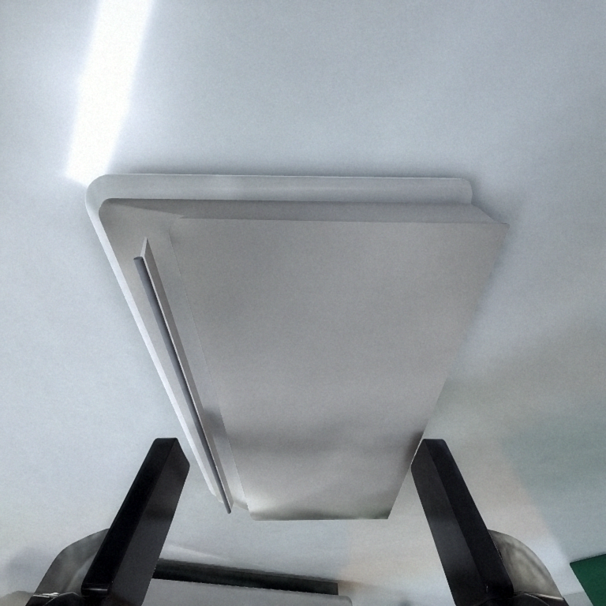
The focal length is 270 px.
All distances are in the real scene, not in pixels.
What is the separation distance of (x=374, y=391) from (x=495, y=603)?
0.051 metres

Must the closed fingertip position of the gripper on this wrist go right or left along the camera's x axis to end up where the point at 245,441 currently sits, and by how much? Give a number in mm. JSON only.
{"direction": "left", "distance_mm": 21}

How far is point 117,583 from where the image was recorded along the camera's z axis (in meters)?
0.063

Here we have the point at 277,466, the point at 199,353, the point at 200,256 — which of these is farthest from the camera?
the point at 277,466

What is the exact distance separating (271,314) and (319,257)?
20mm

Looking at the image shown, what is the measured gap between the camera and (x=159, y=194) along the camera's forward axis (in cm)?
6.6

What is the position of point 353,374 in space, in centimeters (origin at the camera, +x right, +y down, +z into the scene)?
(1.6, 2.2, 8.3)

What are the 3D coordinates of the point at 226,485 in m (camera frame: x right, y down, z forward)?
(-0.038, 0.090, 0.134)

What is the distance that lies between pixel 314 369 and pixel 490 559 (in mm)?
61

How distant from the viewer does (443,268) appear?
6.3 cm

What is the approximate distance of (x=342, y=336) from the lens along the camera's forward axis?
7.4cm

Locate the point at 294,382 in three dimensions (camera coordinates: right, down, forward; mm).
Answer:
(-3, 25, 85)

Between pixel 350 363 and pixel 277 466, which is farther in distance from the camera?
pixel 277 466

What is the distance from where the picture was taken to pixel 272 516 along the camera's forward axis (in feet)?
0.468

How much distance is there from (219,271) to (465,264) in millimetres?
57

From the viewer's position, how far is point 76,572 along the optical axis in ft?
0.214

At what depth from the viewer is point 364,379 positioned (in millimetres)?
84

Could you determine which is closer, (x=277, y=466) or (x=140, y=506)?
(x=140, y=506)

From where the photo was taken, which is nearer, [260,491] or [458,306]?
[458,306]

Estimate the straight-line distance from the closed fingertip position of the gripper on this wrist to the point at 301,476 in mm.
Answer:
32

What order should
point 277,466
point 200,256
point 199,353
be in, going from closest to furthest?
point 200,256
point 199,353
point 277,466

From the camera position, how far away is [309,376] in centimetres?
8.3

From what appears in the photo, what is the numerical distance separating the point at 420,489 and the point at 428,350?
0.054 m

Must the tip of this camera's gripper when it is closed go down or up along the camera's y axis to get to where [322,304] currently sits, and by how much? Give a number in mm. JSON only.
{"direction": "up", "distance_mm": 45}

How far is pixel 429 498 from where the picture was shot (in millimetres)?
87

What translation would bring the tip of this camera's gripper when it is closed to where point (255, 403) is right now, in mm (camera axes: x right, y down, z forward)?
(-15, -12, -18)

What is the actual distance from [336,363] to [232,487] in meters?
0.105
